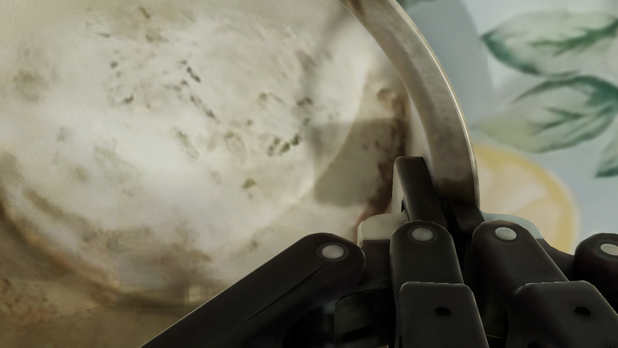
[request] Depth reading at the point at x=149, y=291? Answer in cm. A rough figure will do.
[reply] 23 cm
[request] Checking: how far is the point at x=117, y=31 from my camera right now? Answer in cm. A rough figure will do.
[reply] 18 cm
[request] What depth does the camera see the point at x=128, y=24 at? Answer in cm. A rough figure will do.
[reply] 18 cm
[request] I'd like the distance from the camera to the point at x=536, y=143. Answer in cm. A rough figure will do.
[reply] 20 cm
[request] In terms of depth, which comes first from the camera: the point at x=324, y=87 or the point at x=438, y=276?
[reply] The point at x=438, y=276
